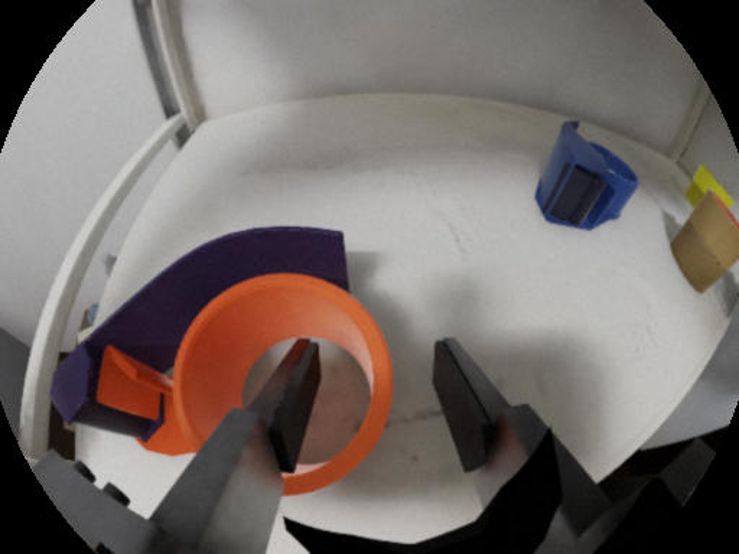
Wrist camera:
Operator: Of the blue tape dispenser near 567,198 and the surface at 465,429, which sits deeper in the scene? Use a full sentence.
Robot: Between the blue tape dispenser near 567,198 and the surface at 465,429, the more distant from the lens is the blue tape dispenser near 567,198.
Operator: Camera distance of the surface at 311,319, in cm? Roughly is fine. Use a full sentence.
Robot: From where the picture was taken, the surface at 311,319 is about 11 cm away.
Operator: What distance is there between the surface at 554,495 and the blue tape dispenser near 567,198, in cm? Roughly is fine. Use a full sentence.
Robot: distance from the surface at 554,495 to the blue tape dispenser near 567,198 is roughly 22 cm
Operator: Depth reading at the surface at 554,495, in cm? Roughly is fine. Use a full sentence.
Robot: Measured from the camera, the surface at 554,495 is 1 cm away.
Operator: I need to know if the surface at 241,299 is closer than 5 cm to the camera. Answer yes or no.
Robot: no
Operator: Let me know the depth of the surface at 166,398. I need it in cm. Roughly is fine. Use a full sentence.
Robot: The distance between the lens and the surface at 166,398 is 10 cm.
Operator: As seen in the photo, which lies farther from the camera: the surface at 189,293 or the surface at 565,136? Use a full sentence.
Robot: Of the surface at 189,293 and the surface at 565,136, the one with the larger depth is the surface at 565,136.
